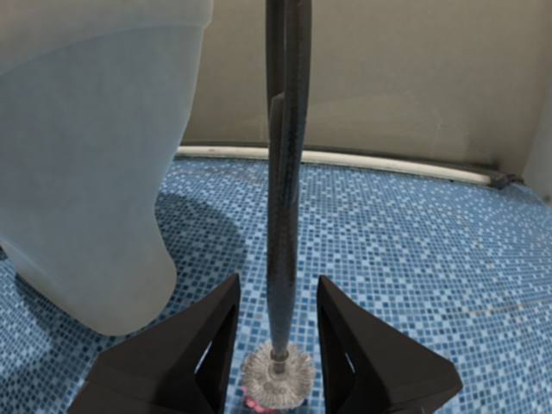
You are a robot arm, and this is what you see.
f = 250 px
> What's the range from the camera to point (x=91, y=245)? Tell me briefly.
Point (x=91, y=245) sits 0.187 m from the camera.
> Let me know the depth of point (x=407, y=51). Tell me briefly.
The camera's distance to point (x=407, y=51) comes out to 0.593 m.
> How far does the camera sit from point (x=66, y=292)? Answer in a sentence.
From where the picture was taken, point (x=66, y=292) is about 0.213 m away.
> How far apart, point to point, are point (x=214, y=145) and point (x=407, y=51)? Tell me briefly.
The distance separating point (x=214, y=145) and point (x=407, y=51) is roughly 0.752 m.
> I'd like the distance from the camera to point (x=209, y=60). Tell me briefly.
The distance between the lens and point (x=209, y=60) is 0.716 m.
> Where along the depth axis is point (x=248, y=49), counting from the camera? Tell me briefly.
Along the camera's viewing axis, point (x=248, y=49) is 0.681 m out.
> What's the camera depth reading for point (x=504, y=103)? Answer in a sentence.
In this image, the depth of point (x=504, y=103) is roughly 0.577 m.
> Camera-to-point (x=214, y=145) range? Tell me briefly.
From the lens, point (x=214, y=145) is about 0.865 m away.
